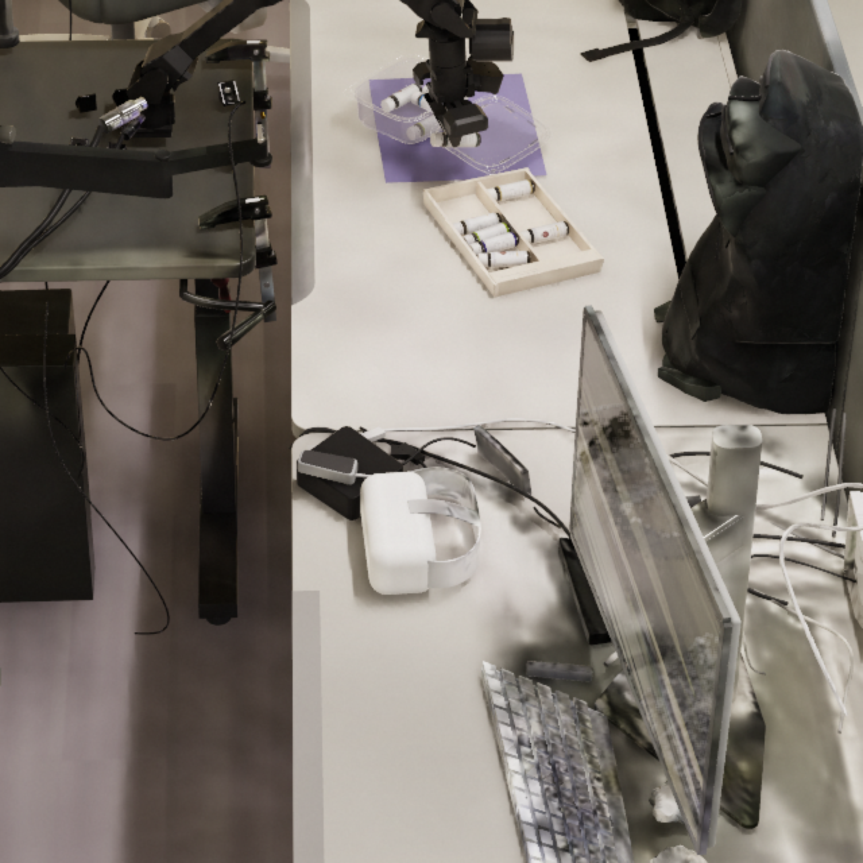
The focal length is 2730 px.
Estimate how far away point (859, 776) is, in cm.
333.1
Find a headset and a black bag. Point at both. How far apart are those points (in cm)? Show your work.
Headset: at (411, 544), depth ≈ 354.4 cm
Black bag: at (794, 229), depth ≈ 370.7 cm
Offset across the image ≈ 66.7 cm
Depth offset = 370.7 - 354.4 = 16.3 cm
Total distance = √(offset across the image² + depth offset²) = √(66.7² + 16.3²) = 68.7 cm
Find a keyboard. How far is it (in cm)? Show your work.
Pixel: (589, 821)
Edge pixels: (505, 774), (613, 748)
Apparent span = √((613 - 505)² + (774 - 748)²) = 111 px
Real span ≈ 14.0 cm
Depth = focal length × real span / apparent span = 2730 × 14.0 / 111 = 344.3 cm
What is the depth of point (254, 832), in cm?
423.0
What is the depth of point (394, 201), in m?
4.335
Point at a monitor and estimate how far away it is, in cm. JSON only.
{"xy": [687, 703], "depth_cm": 304.4}
